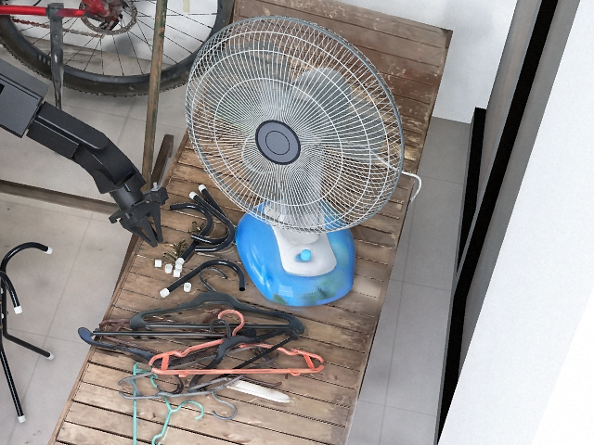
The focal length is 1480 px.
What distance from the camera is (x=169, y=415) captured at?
2.746m

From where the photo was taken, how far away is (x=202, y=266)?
301.2 cm

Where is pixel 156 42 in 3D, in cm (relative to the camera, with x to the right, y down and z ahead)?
(-29.6, -38.0, 311.0)

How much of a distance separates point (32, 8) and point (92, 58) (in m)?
0.396

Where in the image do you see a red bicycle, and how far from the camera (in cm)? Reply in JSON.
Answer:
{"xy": [6, 30], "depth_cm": 369.5}

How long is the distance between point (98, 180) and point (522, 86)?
2.862ft

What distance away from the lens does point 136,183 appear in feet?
9.711

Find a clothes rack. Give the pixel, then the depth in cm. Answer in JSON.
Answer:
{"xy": [165, 146], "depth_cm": 368.4}

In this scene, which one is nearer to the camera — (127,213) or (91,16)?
(127,213)

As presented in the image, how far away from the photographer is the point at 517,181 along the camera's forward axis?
2.900 meters

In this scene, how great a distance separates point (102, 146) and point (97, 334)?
1.238ft

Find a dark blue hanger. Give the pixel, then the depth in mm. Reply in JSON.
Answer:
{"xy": [86, 335], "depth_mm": 2850}

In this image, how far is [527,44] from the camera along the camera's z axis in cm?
293.5

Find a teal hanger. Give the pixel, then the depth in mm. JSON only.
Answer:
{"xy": [167, 419], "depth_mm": 2738}

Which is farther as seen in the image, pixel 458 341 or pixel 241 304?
pixel 458 341

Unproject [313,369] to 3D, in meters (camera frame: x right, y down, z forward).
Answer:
(0.031, 0.284, 2.853)

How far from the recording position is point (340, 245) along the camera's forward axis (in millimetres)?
3049

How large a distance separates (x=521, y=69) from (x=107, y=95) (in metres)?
1.299

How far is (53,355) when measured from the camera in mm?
3235

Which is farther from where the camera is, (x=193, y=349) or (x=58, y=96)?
(x=58, y=96)

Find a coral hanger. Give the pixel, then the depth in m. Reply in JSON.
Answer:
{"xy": [188, 372], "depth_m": 2.796}

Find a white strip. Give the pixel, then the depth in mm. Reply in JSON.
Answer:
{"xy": [260, 392], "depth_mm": 2805}

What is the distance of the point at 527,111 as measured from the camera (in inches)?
116.76
